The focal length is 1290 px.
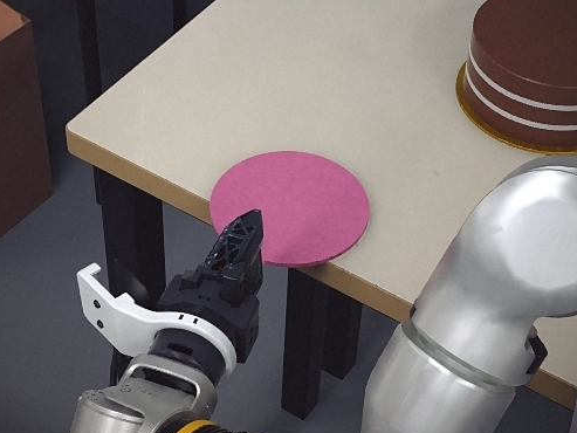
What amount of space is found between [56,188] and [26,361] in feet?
1.166

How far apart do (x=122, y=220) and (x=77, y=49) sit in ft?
4.237

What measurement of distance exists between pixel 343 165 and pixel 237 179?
8.9 centimetres

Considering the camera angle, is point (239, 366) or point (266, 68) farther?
point (239, 366)

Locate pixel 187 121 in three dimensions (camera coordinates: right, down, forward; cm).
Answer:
(-8.4, -7.9, 107.0)

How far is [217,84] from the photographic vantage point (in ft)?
3.623

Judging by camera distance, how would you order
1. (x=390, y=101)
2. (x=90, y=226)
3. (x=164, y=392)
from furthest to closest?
(x=90, y=226) > (x=390, y=101) > (x=164, y=392)

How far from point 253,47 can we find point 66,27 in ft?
4.377

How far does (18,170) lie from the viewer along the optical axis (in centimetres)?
198.0

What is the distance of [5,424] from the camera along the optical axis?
1775 mm

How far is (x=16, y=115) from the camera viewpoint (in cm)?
191.6

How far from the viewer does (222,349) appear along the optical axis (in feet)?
2.652

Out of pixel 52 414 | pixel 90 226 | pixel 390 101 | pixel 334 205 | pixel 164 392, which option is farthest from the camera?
pixel 90 226

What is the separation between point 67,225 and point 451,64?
1047 millimetres

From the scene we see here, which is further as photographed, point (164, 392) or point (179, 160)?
point (179, 160)

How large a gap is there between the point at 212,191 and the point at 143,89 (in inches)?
5.59

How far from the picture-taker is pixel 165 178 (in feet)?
3.350

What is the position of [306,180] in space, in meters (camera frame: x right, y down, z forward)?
(0.014, -0.028, 1.018)

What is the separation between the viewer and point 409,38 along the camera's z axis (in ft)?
3.805

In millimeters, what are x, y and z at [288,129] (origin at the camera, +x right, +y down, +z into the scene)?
(0, -72, 1067)

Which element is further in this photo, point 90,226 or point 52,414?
point 90,226

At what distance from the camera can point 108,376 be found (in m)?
1.839

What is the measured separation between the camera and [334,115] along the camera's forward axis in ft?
3.549
